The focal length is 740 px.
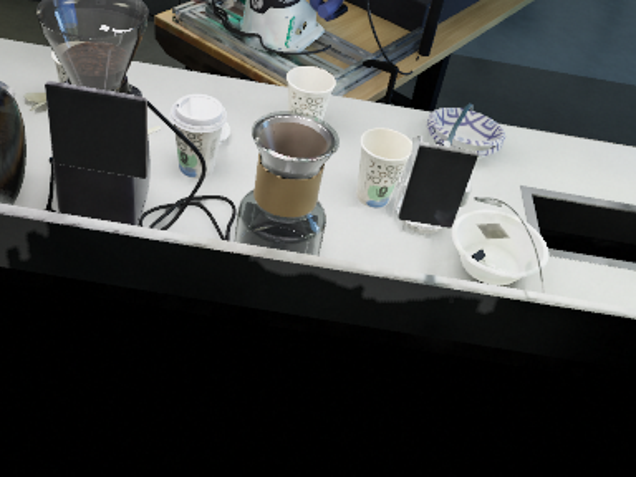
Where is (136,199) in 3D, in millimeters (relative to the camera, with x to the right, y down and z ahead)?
(-269, -58, 1096)

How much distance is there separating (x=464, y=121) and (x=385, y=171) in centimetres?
34.2

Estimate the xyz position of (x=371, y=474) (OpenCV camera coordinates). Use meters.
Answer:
(0.097, 0.426, 1.339)

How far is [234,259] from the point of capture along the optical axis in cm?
99.7

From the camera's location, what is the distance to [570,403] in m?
1.155

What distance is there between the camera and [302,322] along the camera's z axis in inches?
43.43

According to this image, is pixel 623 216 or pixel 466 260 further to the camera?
pixel 623 216

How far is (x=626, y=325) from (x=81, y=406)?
2.897 feet

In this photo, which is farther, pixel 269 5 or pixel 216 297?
pixel 269 5

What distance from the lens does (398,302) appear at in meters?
1.027

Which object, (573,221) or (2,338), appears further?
(573,221)

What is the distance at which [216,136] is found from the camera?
1.198 metres

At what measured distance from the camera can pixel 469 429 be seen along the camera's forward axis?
1224 millimetres

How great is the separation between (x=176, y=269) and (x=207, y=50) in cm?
97.4

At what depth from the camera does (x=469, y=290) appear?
1004mm

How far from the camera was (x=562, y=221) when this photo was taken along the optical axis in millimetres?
1400

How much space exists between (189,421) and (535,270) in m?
0.629
